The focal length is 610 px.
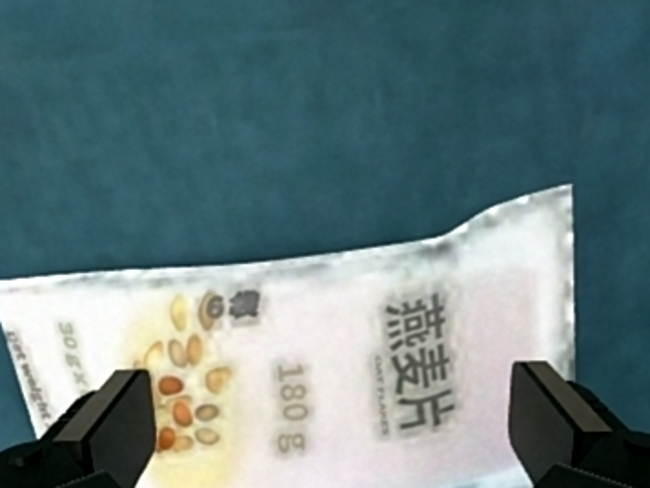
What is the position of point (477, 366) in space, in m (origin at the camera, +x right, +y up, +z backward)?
(0.057, -0.047, -0.223)

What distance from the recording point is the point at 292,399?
216mm

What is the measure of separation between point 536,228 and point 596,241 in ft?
0.074

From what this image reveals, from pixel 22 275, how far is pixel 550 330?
195 mm

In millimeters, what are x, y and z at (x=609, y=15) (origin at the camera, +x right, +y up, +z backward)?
(91, 72, -205)

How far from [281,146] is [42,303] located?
104 mm

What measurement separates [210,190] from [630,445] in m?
0.158

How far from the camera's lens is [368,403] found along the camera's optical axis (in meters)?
0.217

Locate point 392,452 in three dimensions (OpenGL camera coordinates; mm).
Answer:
(25, -79, -221)

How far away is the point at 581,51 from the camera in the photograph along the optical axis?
207 mm

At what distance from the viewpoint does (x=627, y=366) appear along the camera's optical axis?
8.94 inches

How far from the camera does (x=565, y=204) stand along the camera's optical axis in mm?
215

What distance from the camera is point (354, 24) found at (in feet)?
0.675

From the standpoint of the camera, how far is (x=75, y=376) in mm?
222

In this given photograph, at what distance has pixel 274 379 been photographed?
21.5cm

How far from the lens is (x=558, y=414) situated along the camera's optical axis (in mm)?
111
